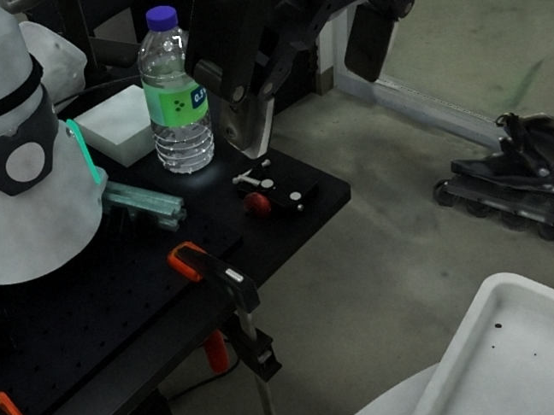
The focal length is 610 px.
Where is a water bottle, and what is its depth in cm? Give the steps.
Pixel: (188, 135)
Edge pixels: (156, 6), (192, 171)
Size in pixels = √((192 - 156)² + (171 - 6)²) = 169 px
Actual size ≈ 18.9 cm
Distance = focal length × actual size / size in pixels = 610 × 18.9 / 169 = 68.2 cm
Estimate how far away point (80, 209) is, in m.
0.562
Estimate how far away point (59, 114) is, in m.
0.840
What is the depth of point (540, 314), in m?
0.610
